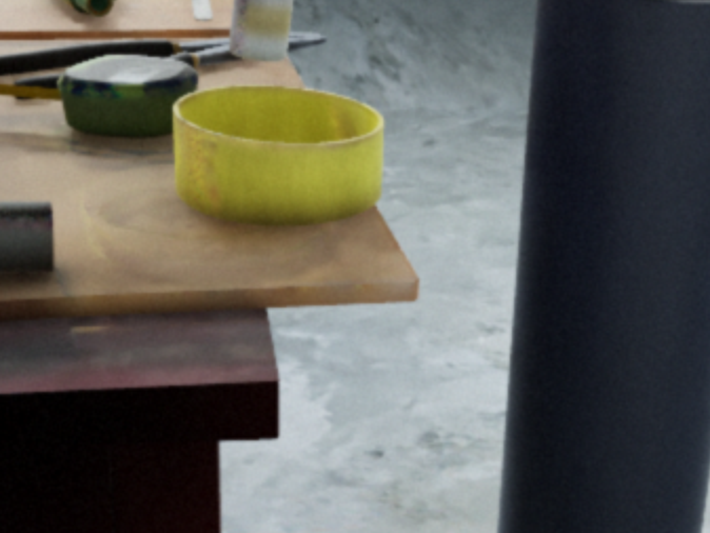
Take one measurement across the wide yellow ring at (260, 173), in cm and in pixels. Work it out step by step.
Real size ≈ 10.8 cm
Edges: (174, 154), (383, 154)
Apparent size = 383 - 174 = 209 px
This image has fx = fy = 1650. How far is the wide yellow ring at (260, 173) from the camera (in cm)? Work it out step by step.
Distance = focal length · real size / apparent size = 1650 · 10.8 / 209 = 85.3 cm
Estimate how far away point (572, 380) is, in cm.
129.8
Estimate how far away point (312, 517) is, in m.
2.009
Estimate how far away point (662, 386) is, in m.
1.291
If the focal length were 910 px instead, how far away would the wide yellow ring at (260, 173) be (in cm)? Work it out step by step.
Distance = focal length · real size / apparent size = 910 · 10.8 / 209 = 47.0 cm
